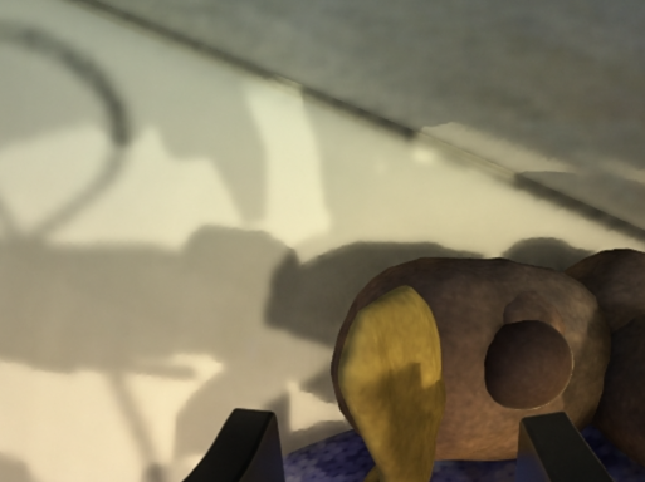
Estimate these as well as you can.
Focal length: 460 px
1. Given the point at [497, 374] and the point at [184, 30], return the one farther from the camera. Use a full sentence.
Of the point at [497, 374] and the point at [184, 30], the one sitting further away is the point at [184, 30].
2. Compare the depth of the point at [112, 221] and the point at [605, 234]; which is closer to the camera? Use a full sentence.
Between the point at [112, 221] and the point at [605, 234], the one that comes first in depth is the point at [112, 221].
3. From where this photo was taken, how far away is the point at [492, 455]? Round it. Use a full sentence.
The camera is separated from the point at [492, 455] by 10 centimeters.
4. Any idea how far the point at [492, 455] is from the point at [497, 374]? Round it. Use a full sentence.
The actual distance between the point at [492, 455] and the point at [497, 374] is close to 3 centimeters.
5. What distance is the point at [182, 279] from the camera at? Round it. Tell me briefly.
The point at [182, 279] is at a depth of 14 centimeters.
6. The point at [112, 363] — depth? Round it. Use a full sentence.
From where the picture was taken, the point at [112, 363] is about 14 centimeters away.
